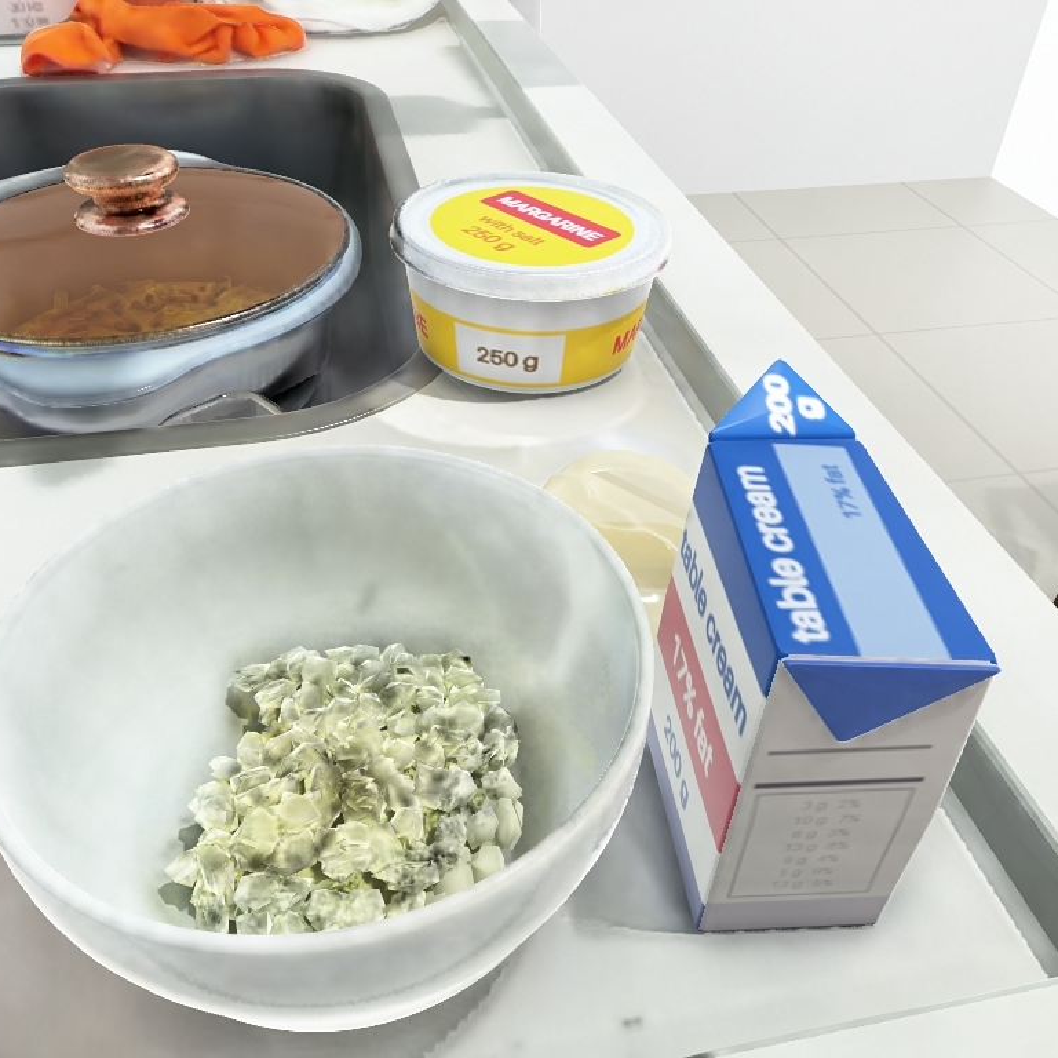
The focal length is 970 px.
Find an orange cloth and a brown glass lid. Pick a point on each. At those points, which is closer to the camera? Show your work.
Orange cloth: pixel (226, 36), depth: about 74.3 cm
Brown glass lid: pixel (29, 292), depth: about 50.9 cm
Comparison: 50.9 < 74.3
Closer: brown glass lid
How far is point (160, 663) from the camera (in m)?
0.224
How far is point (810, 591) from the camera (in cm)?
16.9
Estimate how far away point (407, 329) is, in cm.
52.0
